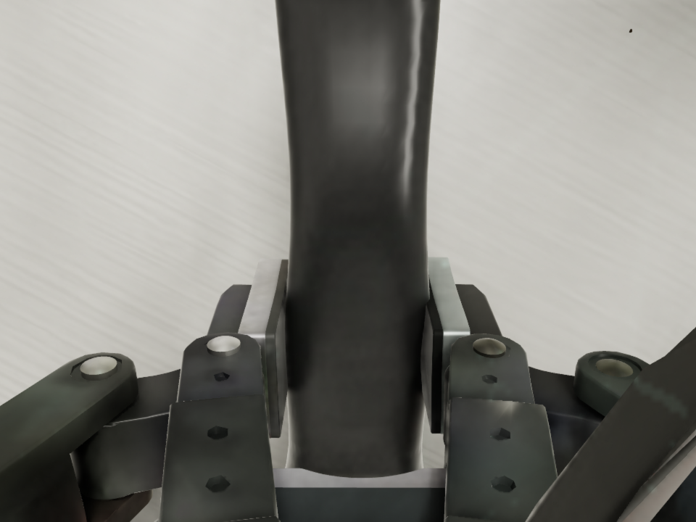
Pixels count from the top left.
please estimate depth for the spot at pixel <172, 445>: The picture puts the spot at pixel <172, 445> at a depth of 8.6 centimetres.
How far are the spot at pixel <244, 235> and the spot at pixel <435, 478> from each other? The direct distance between the spot at pixel <244, 235> and the spot at pixel <435, 478> works out to 15.5 centimetres.
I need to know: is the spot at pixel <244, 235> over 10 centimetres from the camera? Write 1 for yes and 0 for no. 1
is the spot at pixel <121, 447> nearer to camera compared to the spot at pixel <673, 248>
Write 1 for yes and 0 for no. 1
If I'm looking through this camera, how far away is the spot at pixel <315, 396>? The spot at pixel <315, 396> lies at roughly 14.4 centimetres from the camera.
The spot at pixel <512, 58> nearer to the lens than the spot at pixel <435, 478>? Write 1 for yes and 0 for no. 0
